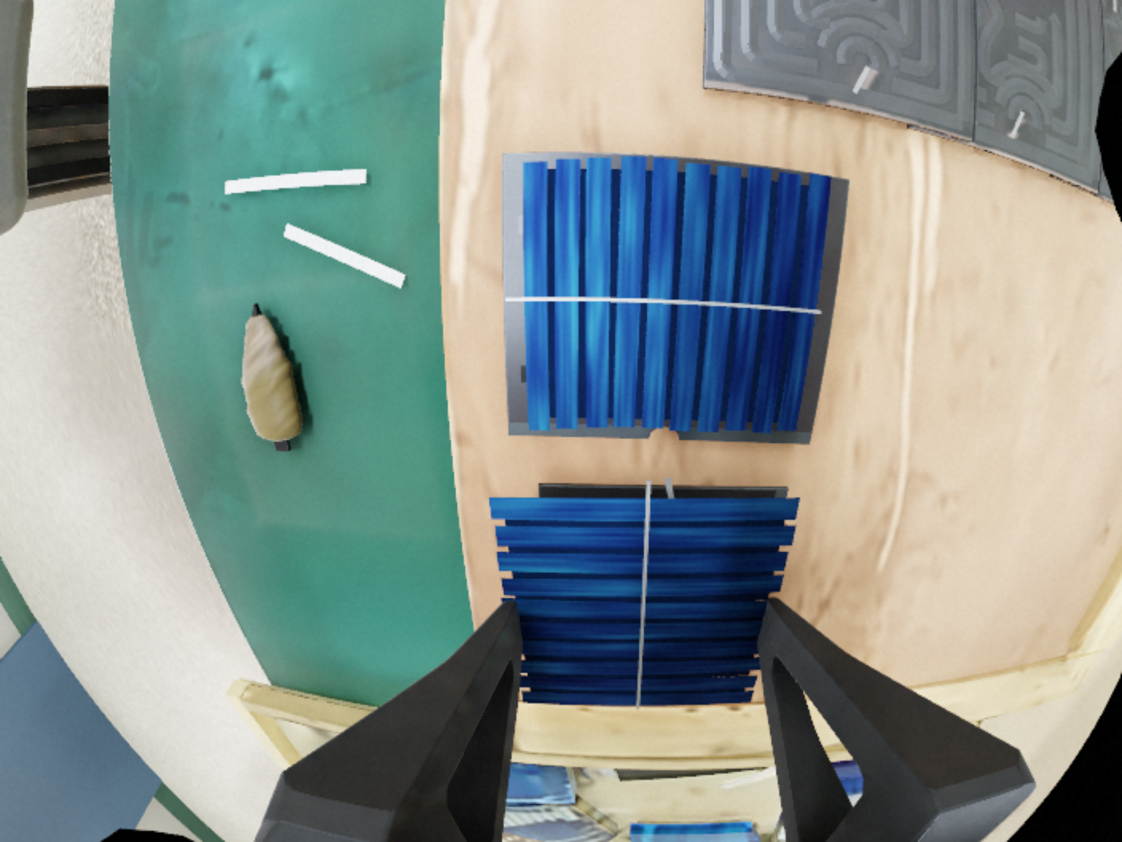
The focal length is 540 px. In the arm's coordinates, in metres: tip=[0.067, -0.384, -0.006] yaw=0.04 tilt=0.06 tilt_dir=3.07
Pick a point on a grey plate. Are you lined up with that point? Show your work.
Grey plate: pixel (512, 212)
Where the gripper would land: (643, 546)
Error right in the picture: about -0.031 m
Error up in the picture: about 0.091 m
Picture right, in the arm's axes = (cos(yaw), sin(yaw)) = (cos(0.04), sin(0.04)) = (0.999, 0.040)
Picture up, in the arm's axes = (-sin(yaw), cos(yaw)) = (-0.040, 0.999)
Move = error right * picture right + error up * picture up = -0.031 * (0.999, 0.040) + 0.091 * (-0.040, 0.999) = (-0.035, 0.090) m
Target = tip + move = (0.067, -0.384) + (-0.035, 0.090) = (0.032, -0.294) m
Distance to move = sqrt((-0.035)^2 + 0.090^2) = 0.097 m
Lined up (within 0.02 m)? 0.097 >= 0.02, so no
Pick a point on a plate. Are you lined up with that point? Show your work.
Plate: pixel (832, 0)
Where the gripper would land: (643, 546)
Error right in the picture: about 0.041 m
Error up in the picture: about 0.147 m
Picture right, in the arm's axes = (cos(yaw), sin(yaw)) = (cos(0.04), sin(0.04)) = (0.999, 0.040)
Picture up, in the arm's axes = (-sin(yaw), cos(yaw)) = (-0.040, 0.999)
Move = error right * picture right + error up * picture up = 0.041 * (0.999, 0.040) + 0.147 * (-0.040, 0.999) = (0.035, 0.148) m
Target = tip + move = (0.067, -0.384) + (0.035, 0.148) = (0.102, -0.236) m
Distance to move = sqrt(0.035^2 + 0.148^2) = 0.152 m
Lined up (within 0.02 m)? 0.152 >= 0.02, so no
